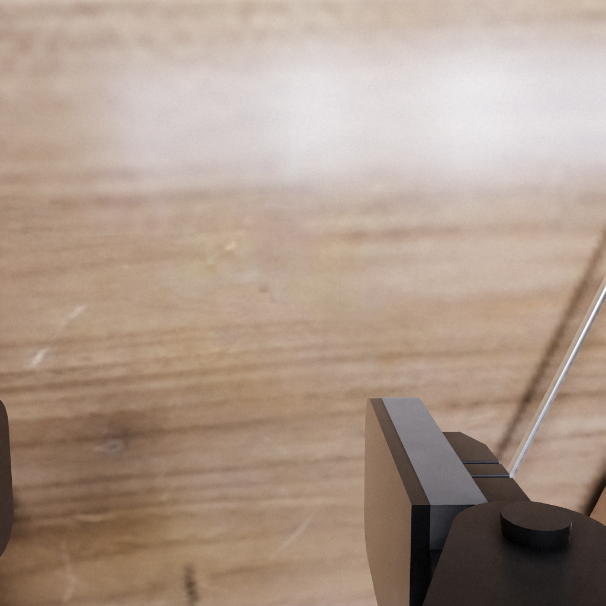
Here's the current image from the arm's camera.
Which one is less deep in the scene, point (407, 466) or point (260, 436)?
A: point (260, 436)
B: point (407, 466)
B: point (407, 466)
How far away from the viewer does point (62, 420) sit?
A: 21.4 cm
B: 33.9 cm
A: 21.4 cm
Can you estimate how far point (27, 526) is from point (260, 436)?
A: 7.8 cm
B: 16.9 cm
A: 7.8 cm
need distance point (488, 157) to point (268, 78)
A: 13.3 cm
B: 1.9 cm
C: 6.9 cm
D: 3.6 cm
C: 6.9 cm
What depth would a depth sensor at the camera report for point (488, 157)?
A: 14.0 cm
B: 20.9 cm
B: 20.9 cm
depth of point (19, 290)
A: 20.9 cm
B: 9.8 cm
A: 20.9 cm
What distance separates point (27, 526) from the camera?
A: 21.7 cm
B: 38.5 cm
A: 21.7 cm
